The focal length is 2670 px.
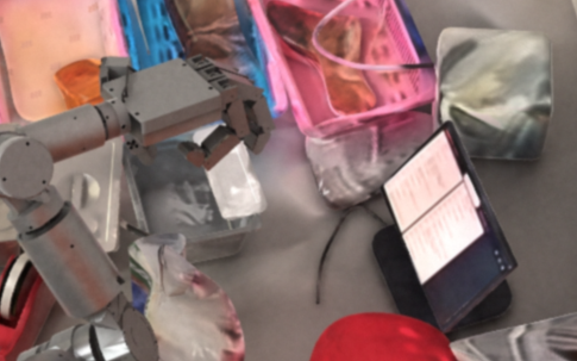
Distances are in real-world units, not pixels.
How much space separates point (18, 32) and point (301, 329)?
23.19 inches

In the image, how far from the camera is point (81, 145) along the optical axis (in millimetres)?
2939

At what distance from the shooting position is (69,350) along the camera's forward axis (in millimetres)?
2948

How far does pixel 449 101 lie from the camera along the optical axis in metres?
3.48

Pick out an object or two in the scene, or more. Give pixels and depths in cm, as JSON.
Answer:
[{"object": "black screen device stand", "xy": [430, 263], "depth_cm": 339.9}, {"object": "greyish-green rounded block", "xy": [480, 97], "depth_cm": 348.3}]

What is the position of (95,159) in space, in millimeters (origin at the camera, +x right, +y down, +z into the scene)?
(-248, -28, 3441)

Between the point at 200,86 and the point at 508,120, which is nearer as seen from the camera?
the point at 200,86

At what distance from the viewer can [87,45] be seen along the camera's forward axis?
3647 mm

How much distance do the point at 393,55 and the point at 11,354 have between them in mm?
697

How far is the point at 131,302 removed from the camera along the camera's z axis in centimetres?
335.5

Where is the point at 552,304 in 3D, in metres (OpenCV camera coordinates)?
(0.343, 0.161, 3.472)

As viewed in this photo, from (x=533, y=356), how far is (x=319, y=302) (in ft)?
0.99

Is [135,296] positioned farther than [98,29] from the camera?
No

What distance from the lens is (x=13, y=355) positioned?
10.992ft

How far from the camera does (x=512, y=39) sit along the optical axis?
3.53 metres

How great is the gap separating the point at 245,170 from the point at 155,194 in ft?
0.50

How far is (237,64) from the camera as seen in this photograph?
359.7 cm
